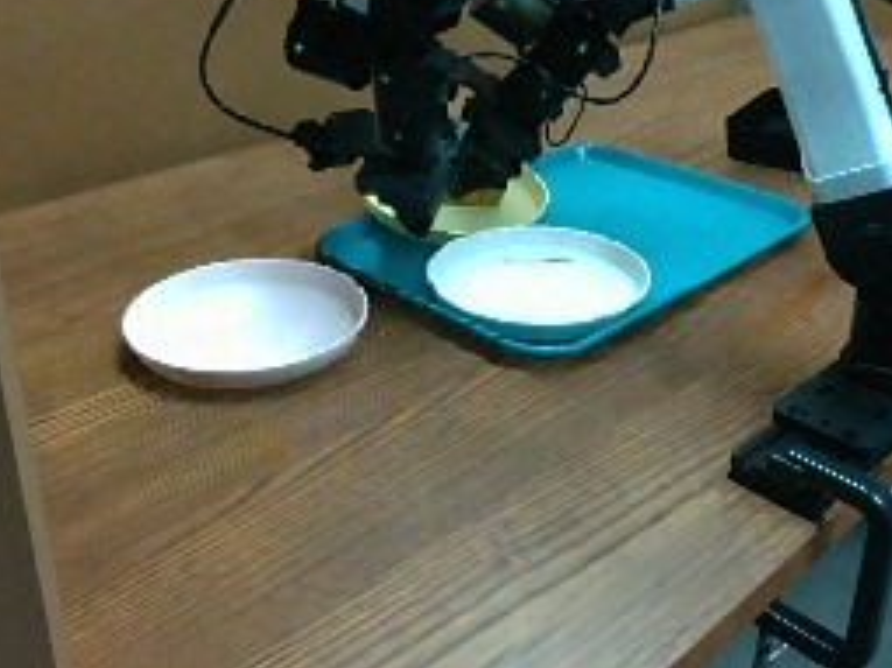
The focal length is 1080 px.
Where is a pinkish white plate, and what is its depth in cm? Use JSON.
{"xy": [232, 344], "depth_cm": 82.1}
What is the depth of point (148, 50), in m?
1.150
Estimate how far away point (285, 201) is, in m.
1.100
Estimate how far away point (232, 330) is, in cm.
84.1
